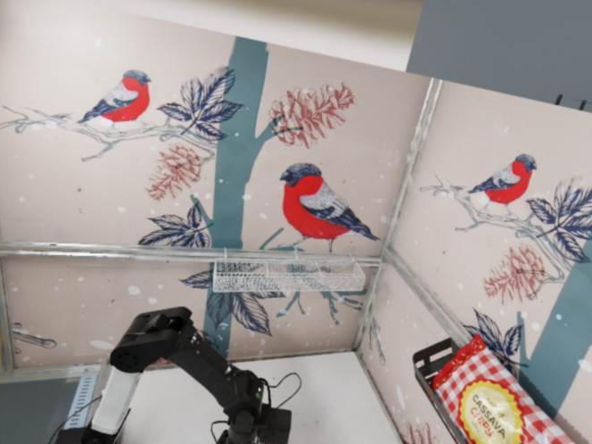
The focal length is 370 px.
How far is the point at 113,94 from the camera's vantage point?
33.26 inches

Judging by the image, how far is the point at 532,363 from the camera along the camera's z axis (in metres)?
0.71

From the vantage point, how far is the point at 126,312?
3.635ft

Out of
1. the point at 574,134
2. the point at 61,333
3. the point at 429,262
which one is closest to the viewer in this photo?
the point at 574,134

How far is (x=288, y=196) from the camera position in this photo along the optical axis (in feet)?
3.47

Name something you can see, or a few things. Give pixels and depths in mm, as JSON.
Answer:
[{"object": "black basket", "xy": [424, 384], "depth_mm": 787}]

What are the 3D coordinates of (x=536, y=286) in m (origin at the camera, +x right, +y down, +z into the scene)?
(0.475, 0.126, 0.700)

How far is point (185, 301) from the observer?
113.9cm

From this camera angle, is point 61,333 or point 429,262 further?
point 61,333

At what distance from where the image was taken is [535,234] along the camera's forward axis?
0.70 m

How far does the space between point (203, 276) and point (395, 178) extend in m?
0.64

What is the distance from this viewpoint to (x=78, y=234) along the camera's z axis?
973 mm

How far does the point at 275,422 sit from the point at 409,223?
0.64 meters

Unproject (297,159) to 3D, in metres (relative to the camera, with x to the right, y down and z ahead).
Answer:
(0.008, -0.176, 1.011)

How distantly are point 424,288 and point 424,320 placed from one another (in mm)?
97

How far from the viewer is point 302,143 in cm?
99.3

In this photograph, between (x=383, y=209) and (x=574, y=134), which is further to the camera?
(x=383, y=209)

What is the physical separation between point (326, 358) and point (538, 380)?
70.2cm
